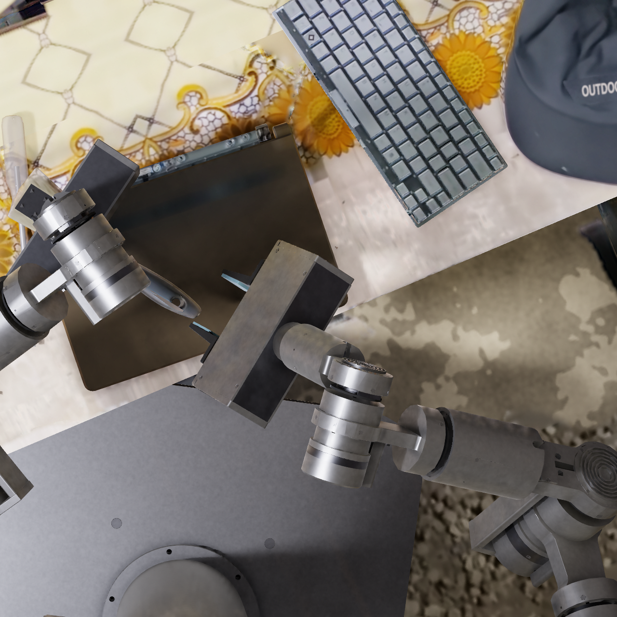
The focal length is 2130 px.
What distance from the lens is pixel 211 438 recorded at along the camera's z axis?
2582mm

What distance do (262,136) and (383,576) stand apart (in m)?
0.72

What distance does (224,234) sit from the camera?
207.5cm

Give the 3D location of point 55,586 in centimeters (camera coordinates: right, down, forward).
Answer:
(-30.5, 33.5, 256.5)

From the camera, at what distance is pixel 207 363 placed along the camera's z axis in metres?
1.89

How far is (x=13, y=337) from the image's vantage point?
68.37 inches

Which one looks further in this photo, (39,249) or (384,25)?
(384,25)

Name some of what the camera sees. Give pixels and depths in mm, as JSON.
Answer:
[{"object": "paintbrush", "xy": [162, 291], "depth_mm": 2009}, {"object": "clear handled screwdriver", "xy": [17, 165], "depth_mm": 2071}, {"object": "grey laptop keyboard", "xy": [377, 40], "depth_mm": 2114}]

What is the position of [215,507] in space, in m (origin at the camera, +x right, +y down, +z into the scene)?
(-0.113, 0.241, 2.581)

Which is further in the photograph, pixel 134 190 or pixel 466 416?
pixel 134 190

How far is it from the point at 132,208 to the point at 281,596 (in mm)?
696

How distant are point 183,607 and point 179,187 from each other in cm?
41.1

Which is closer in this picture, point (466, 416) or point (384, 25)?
point (466, 416)

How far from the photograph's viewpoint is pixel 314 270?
183.4cm

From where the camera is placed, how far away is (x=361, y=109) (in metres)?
2.11

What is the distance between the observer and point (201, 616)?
2022 mm

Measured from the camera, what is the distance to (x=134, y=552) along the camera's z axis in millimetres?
2573

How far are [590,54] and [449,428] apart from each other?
529 mm
